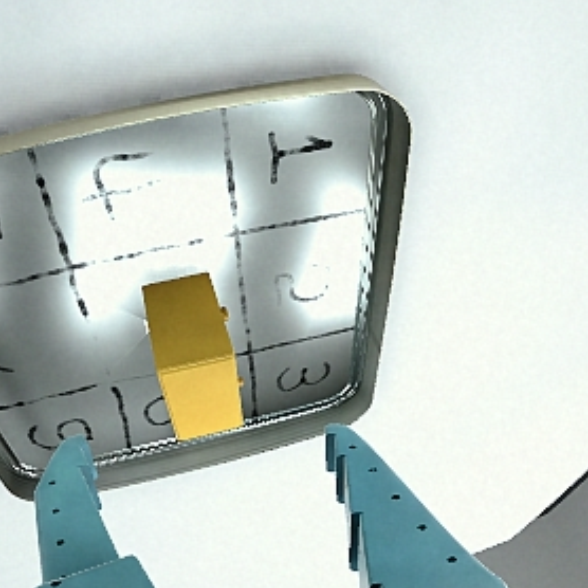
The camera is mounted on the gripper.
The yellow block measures 24 mm across.
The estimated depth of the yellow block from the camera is 158 mm.
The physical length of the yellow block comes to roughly 54 mm.
